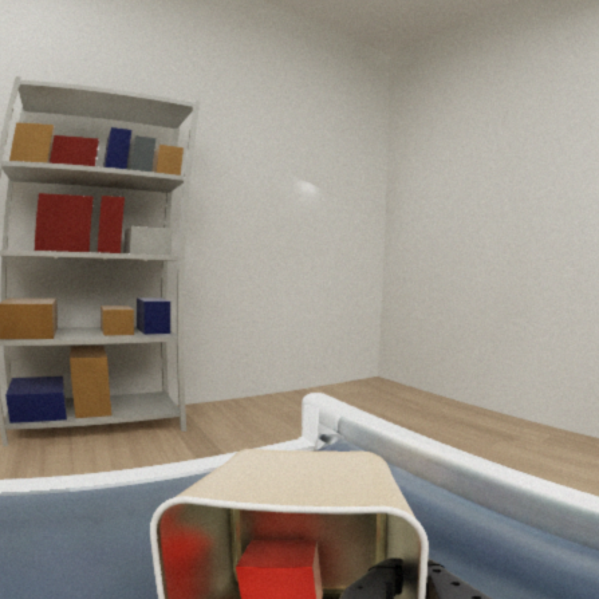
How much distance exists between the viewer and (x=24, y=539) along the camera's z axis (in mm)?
173

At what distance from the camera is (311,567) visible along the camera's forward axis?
0.124m

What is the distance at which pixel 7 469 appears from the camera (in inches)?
51.80

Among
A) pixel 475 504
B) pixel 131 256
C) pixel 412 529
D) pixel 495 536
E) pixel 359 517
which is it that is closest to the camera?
pixel 412 529

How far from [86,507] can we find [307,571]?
0.619ft

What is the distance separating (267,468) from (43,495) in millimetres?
219

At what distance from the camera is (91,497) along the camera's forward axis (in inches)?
9.34

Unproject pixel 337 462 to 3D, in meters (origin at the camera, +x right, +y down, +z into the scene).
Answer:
(0.013, 0.063, 0.142)

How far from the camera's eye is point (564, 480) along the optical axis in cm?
137.3

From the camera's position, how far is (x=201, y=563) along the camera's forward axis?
120 mm

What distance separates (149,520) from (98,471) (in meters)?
1.618

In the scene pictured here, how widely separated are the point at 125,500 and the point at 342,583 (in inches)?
6.85

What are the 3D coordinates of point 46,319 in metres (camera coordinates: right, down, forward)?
(-1.237, 0.101, 1.650)

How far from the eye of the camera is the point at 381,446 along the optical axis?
0.318 metres

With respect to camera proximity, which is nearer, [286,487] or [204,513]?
[286,487]

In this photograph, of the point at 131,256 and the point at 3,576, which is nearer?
the point at 3,576

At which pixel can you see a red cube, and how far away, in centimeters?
(271,595), 12.3 centimeters

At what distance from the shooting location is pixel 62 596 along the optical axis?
137 mm
